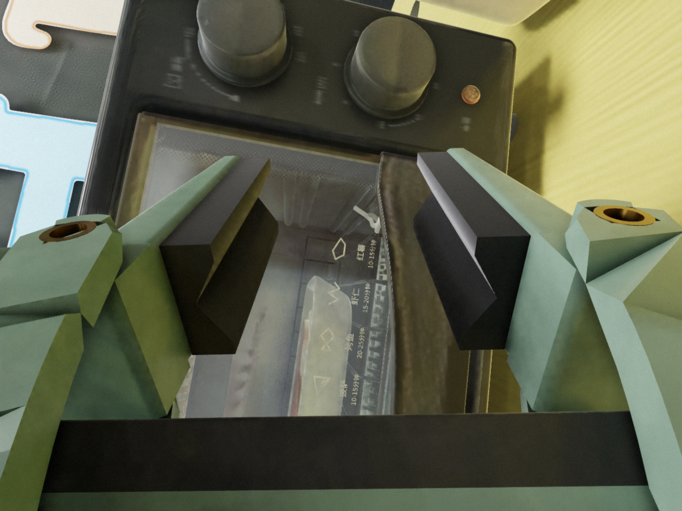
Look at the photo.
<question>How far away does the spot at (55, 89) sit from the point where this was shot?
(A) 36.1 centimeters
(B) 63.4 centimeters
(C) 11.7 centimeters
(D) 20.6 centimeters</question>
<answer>(B) 63.4 centimeters</answer>
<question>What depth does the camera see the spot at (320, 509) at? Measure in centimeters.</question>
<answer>2.1 centimeters.</answer>
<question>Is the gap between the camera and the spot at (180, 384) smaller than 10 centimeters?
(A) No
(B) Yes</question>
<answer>(B) Yes</answer>
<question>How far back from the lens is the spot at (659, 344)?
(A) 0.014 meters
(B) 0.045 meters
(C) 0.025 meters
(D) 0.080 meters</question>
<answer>(C) 0.025 meters</answer>
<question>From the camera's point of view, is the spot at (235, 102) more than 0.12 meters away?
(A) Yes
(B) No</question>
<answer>(A) Yes</answer>
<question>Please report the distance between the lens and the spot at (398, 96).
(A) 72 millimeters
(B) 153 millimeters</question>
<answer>(B) 153 millimeters</answer>
